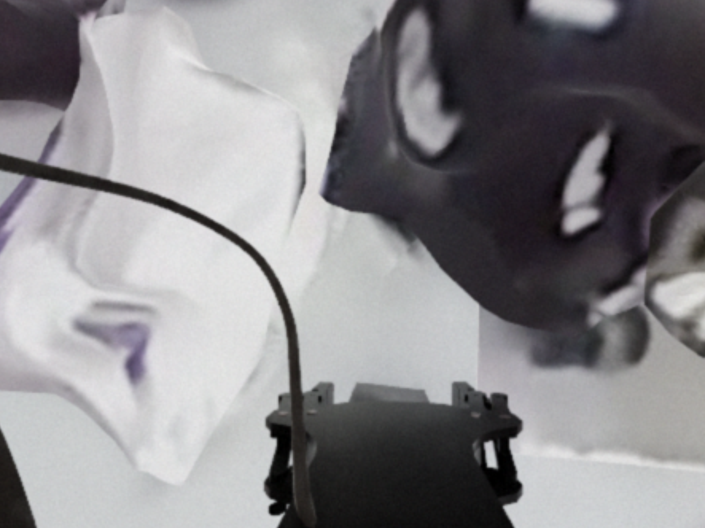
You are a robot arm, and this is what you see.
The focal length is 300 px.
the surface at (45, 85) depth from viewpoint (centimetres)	22
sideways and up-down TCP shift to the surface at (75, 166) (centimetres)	left by 21 / up by 15
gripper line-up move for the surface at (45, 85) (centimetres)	left by 25 / up by 22
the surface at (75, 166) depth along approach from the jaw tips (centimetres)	2
